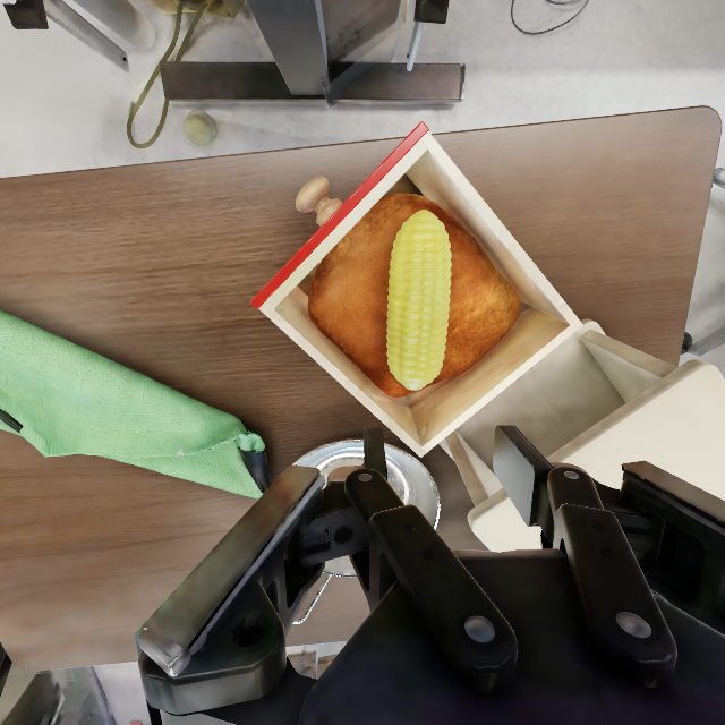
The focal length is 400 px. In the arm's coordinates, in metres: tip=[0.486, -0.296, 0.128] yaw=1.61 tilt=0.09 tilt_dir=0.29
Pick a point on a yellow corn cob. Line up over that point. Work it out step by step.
Yellow corn cob: at (416, 288)
Spot straight below the gripper: (415, 389)
Error right in the picture ≈ -0.004 m
Error up in the picture ≈ 0.056 m
Picture right, in the arm's axes = (cos(yaw), sin(yaw)) = (cos(1.61), sin(1.61)) = (-0.039, 0.999)
Picture up, in the arm's axes = (-sin(yaw), cos(yaw)) = (-0.999, -0.039)
Move = error right × picture right + error up × picture up = -0.004 × (-0.039, 0.999) + 0.056 × (-0.999, -0.039) = (-0.056, -0.006) m
Goal = tip + move = (0.486, -0.296) + (-0.056, -0.006) = (0.430, -0.302) m
Length of the move = √((-0.056)² + (-0.006)²) = 0.056 m
Lined up before the move (within 0.02 m)? 0.056 ≥ 0.02, so no
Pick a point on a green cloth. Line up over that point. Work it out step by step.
Green cloth: at (86, 409)
Spot straight below the gripper: (415, 389)
Error right in the picture ≈ -0.235 m
Error up in the picture ≈ -0.045 m
Picture right, in the arm's axes = (cos(yaw), sin(yaw)) = (cos(1.61), sin(1.61)) = (-0.039, 0.999)
Picture up, in the arm's axes = (-sin(yaw), cos(yaw)) = (-0.999, -0.039)
Move = error right × picture right + error up × picture up = -0.235 × (-0.039, 0.999) + (-0.045) × (-0.999, -0.039) = (0.054, -0.233) m
Goal = tip + move = (0.486, -0.296) + (0.054, -0.233) = (0.540, -0.529) m
Length of the move = √(0.054² + (-0.233)²) = 0.239 m
Lined up before the move (within 0.02 m)? 0.239 ≥ 0.02, so no
